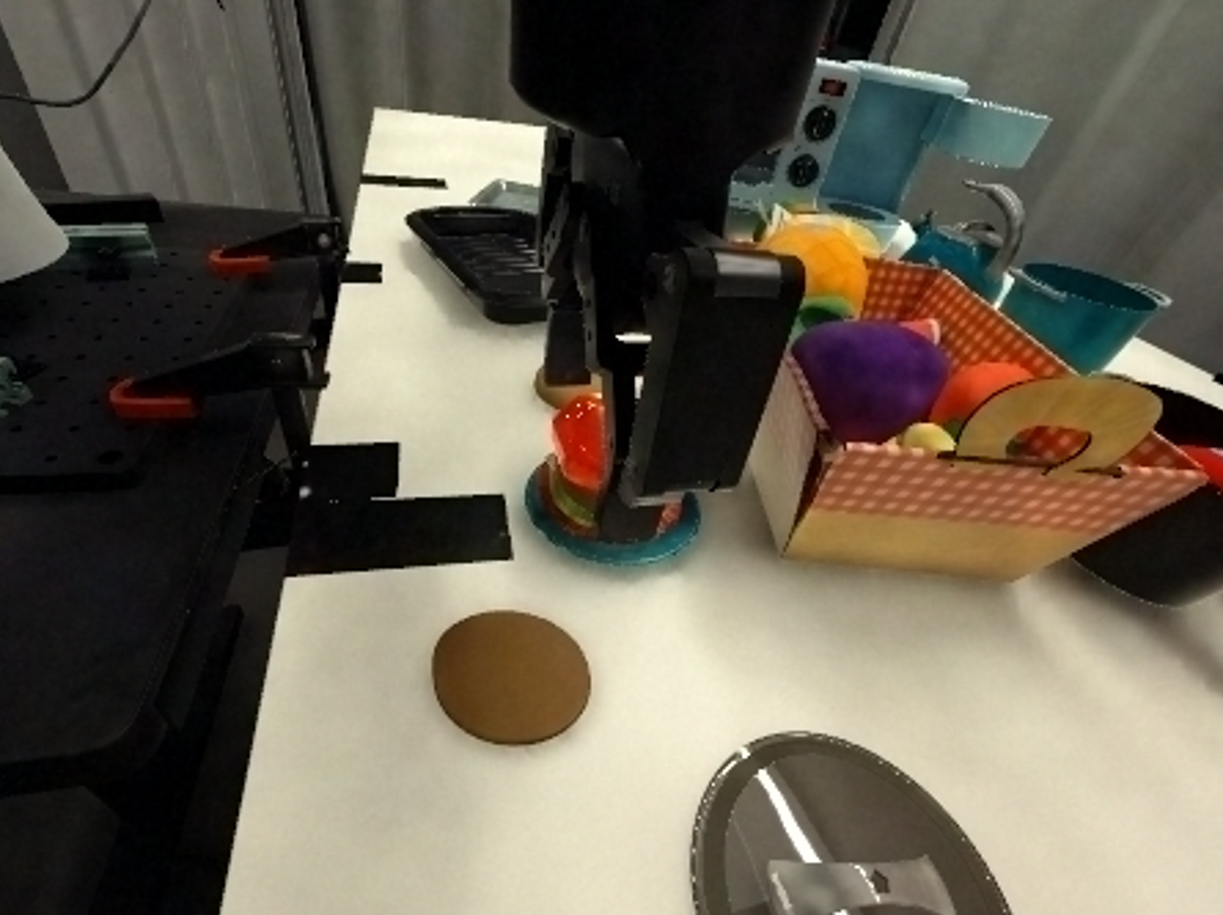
1. is the brown disc thinner than 3 inches across
Yes
2. What distance is the teal kettle located at (966, 267) from the camera at? (in inches) Round it.
25
3. How far is the brown disc located at (526, 702) located from the teal kettle located at (966, 267)? (in inches) Round it.
27
4. Camera-to-brown disc range? (in inches) Round it.
9
